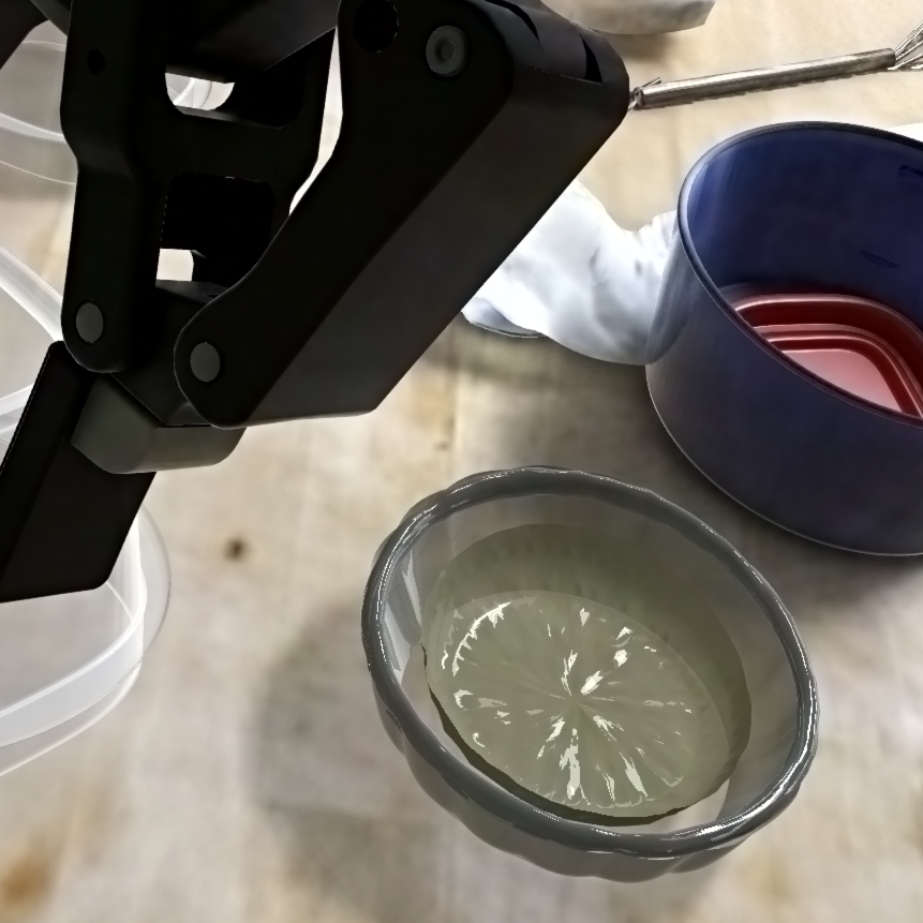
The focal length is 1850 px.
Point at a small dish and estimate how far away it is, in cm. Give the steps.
Pixel: (655, 615)
Opposite edges: (401, 521), (765, 825)
Span in the image = sqrt((765 - 401)^2 + (825 - 521)^2) = 474 px
Real span ≈ 9.4 cm
Depth = focal length * real span / span in the image = 1850 * 9.4 / 474 = 36.7 cm
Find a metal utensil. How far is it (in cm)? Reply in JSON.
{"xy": [680, 88], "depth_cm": 56.6}
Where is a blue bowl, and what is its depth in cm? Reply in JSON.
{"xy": [867, 191], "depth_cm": 47.6}
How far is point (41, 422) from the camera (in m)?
0.23
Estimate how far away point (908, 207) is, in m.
0.48
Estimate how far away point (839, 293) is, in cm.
49.5
